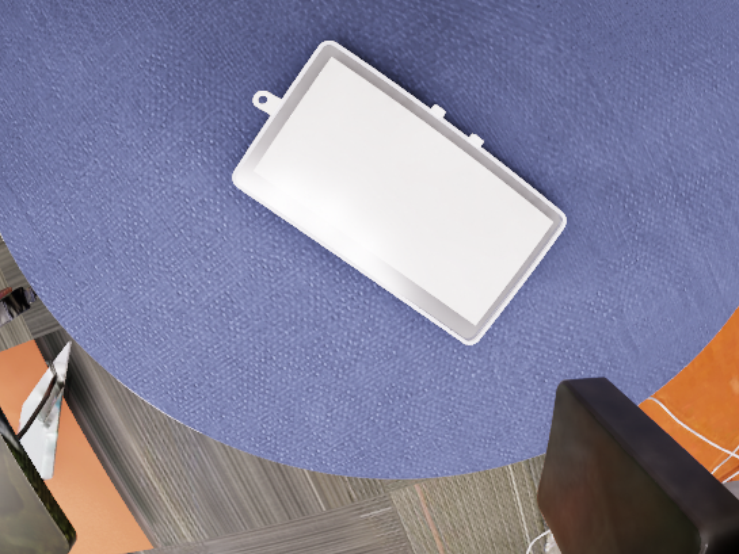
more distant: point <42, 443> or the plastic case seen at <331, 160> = point <42, 443>
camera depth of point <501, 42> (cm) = 31.2
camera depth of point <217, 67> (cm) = 30.8
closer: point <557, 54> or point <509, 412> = point <557, 54>
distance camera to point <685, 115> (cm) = 32.8
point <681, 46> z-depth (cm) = 31.6
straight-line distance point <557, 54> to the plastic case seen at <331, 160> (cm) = 15.1
